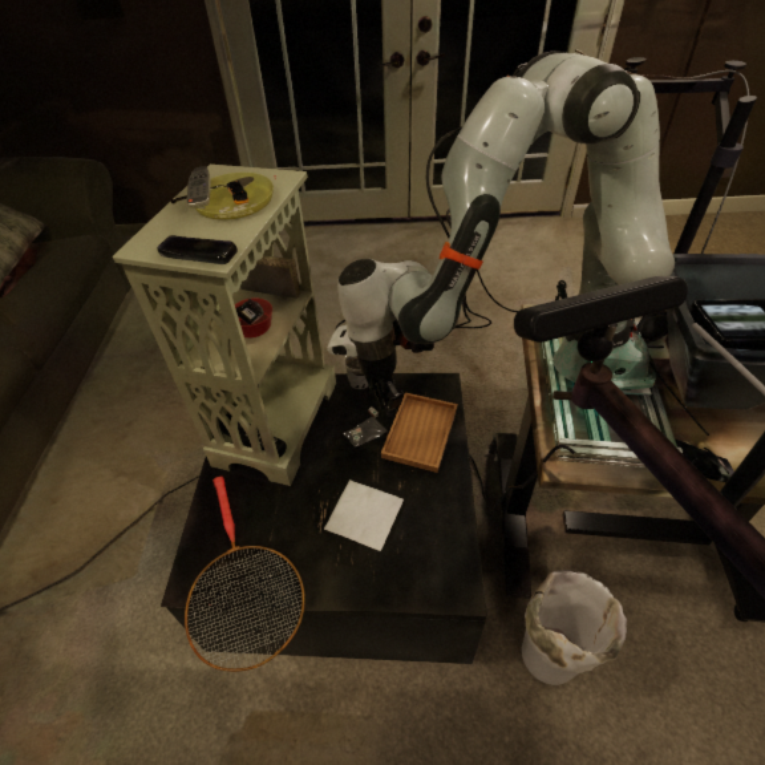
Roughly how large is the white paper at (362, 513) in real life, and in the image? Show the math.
Real size ≈ 16.1 cm
Opposite edges: (337, 503), (391, 525)
Size in the image = √((391 - 337)² + (525 - 503)²) = 58 px
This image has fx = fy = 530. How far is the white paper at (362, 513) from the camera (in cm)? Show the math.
Distance = focal length × real size / size in the image = 530 × 16.1 / 58 = 147.1 cm
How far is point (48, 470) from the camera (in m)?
2.095
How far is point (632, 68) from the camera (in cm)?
135.1
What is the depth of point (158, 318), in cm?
116.5
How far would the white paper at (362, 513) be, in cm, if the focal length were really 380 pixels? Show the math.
Distance = focal length × real size / size in the image = 380 × 16.1 / 58 = 105.5 cm
